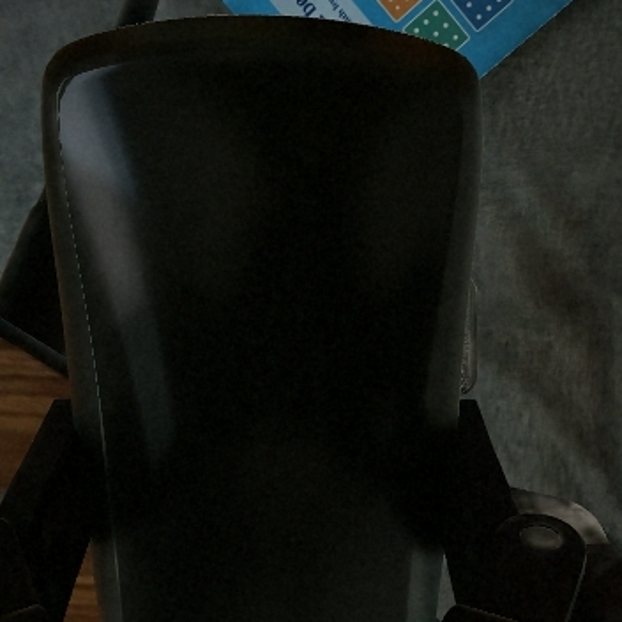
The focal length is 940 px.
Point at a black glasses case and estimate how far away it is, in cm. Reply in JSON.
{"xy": [191, 188], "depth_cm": 12.4}
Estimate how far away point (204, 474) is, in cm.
14.1
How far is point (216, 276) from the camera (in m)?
0.127
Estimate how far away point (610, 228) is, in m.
0.751
